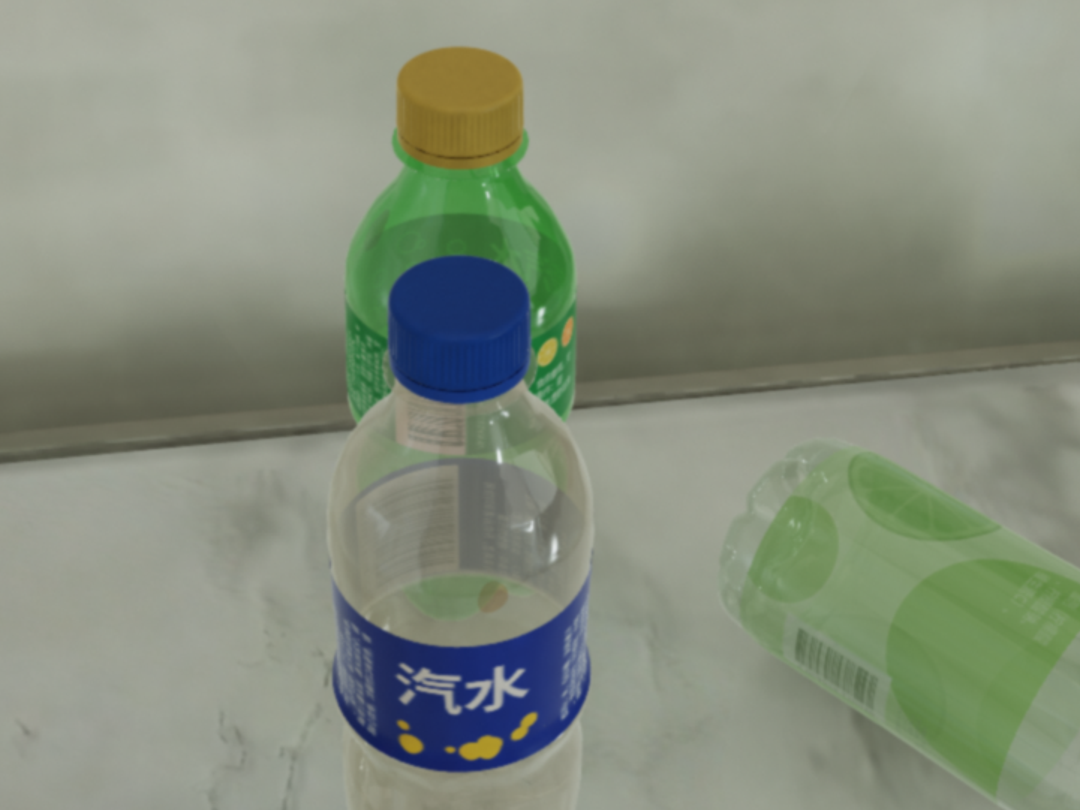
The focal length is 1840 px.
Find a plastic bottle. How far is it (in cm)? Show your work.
Location: (1025, 623)
Endpoints: (942, 766), (1065, 561)
Span in pixels = sqrt((1065 - 942)^2 + (766 - 561)^2) = 239 px
Real span ≈ 5.9 cm
Depth = focal length * real span / span in pixels = 1840 * 5.9 / 239 = 45.4 cm
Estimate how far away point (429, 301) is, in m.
0.35
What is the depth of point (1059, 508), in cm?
55.6
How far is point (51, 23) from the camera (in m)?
0.54
